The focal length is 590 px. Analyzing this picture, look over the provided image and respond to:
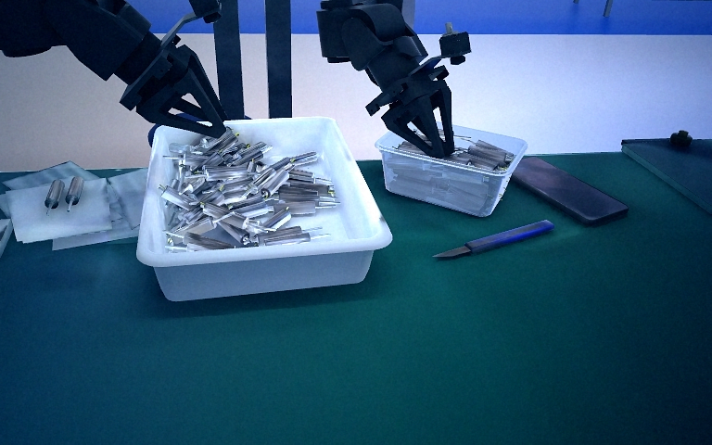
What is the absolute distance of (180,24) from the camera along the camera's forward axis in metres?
0.58

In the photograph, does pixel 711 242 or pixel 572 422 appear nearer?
pixel 572 422

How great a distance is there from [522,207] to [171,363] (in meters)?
0.48

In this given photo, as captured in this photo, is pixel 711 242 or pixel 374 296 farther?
pixel 711 242

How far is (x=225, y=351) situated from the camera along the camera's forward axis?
525 mm

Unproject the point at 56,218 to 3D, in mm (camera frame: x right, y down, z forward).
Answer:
(-344, -5, 675)

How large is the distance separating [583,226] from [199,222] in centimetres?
46.6

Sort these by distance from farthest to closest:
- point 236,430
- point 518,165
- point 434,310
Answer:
point 518,165 > point 434,310 > point 236,430

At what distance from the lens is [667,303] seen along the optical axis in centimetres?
61.2

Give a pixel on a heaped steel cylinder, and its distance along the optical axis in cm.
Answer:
(215, 174), 71.5 cm

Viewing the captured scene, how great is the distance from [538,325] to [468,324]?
0.224ft

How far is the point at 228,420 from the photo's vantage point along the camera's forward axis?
46.2cm

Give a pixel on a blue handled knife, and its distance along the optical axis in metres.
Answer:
[544, 224], 0.720 metres

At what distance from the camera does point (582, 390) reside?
0.51 m

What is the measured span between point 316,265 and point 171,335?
15.2 cm

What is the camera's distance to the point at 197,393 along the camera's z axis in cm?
48.3

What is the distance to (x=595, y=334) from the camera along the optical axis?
1.860 ft

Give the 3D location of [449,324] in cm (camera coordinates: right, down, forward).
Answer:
(9.0, 9.8, 57.0)

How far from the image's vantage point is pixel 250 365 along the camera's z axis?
512 millimetres
